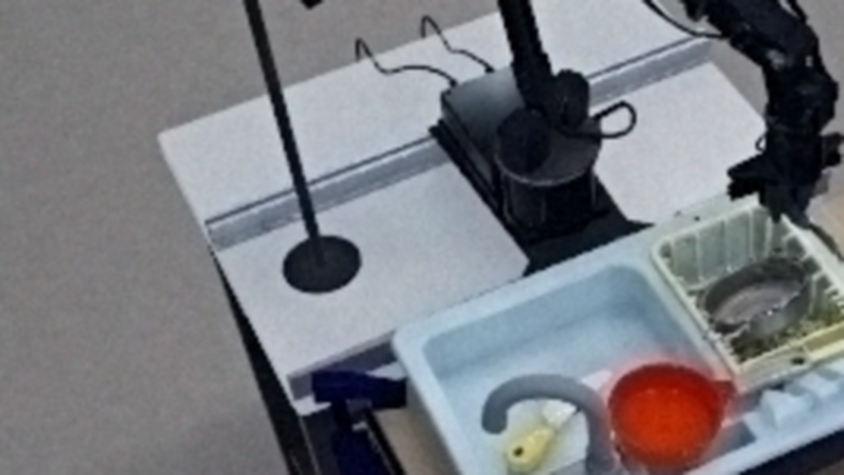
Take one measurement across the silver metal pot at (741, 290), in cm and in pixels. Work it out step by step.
True span ~ 9.9 cm
Opposite edges: (699, 311), (808, 284)
Span in the image = sqrt((808 - 699)**2 + (311 - 284)**2) = 112 px
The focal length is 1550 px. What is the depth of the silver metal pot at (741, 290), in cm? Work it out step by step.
Distance = focal length * true span / span in the image = 1550 * 9.9 / 112 = 137.0 cm
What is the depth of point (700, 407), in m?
1.268
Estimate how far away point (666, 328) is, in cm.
135.7
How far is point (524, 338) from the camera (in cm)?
137.9
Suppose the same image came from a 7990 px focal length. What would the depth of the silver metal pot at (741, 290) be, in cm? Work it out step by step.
Distance = focal length * true span / span in the image = 7990 * 9.9 / 112 = 706.3 cm
